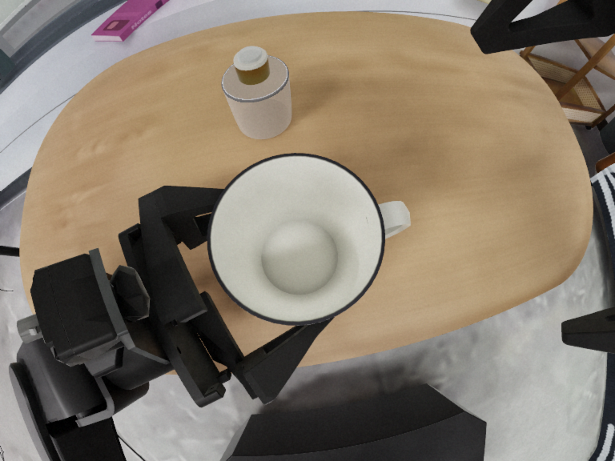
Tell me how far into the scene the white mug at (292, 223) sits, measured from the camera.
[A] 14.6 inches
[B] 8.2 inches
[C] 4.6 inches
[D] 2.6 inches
B
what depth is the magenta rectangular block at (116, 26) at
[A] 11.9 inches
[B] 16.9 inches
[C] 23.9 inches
B
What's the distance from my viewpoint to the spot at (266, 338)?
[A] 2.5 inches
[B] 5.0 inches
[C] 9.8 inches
C
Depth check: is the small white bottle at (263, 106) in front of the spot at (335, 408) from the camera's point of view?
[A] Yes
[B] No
A
